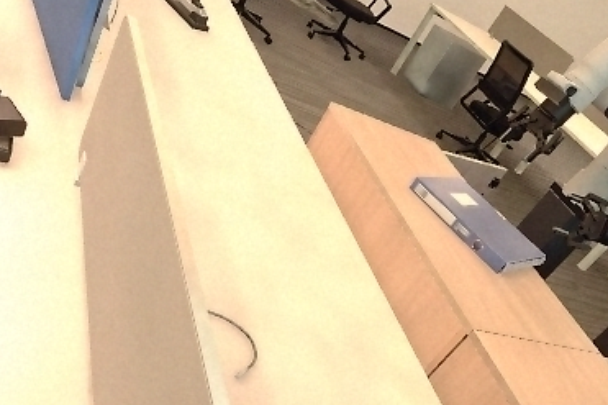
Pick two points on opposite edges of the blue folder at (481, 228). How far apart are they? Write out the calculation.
Physical size ≈ 33.2 cm
Edges: (425, 177), (523, 267)
Size in pixels = sqrt((523 - 425)^2 + (267 - 177)^2) = 133 px
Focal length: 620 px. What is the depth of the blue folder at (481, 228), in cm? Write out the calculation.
Distance from the camera = focal length * physical size / size in pixels = 620 * 33.2 / 133 = 154.8 cm
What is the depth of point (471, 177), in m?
2.224
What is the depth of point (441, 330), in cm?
128.2
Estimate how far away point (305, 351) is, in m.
1.161
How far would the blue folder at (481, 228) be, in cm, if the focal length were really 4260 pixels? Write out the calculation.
Distance from the camera = focal length * physical size / size in pixels = 4260 * 33.2 / 133 = 1063.4 cm
